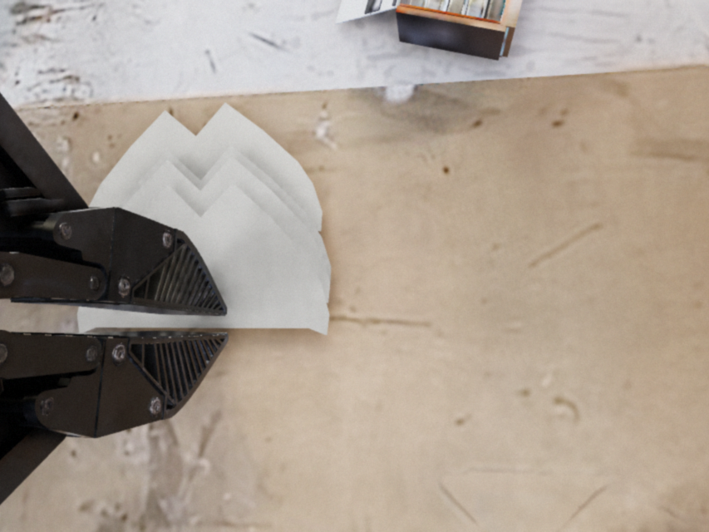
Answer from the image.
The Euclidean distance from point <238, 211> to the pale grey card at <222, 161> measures 2.3 cm.
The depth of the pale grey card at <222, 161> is 21.2 cm.
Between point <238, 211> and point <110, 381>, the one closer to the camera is point <110, 381>.
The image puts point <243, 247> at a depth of 20.5 cm.
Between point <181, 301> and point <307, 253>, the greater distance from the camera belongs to point <307, 253>.
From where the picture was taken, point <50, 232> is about 11.1 cm away.
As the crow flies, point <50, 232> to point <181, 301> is 5.8 cm.
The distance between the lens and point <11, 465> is 10.8 cm.
